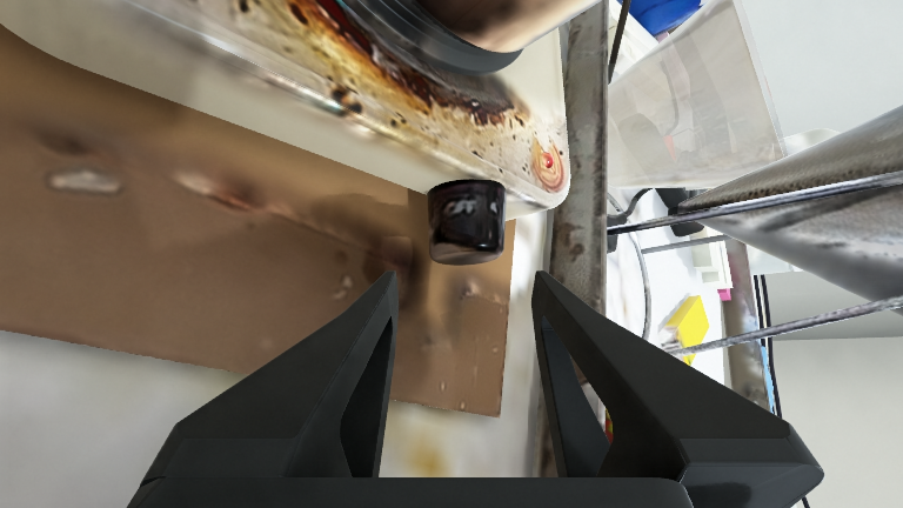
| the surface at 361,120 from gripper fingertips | 59 millimetres |
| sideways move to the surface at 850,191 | 162 millimetres right |
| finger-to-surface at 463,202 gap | 36 millimetres |
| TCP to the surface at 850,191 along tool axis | 52 millimetres |
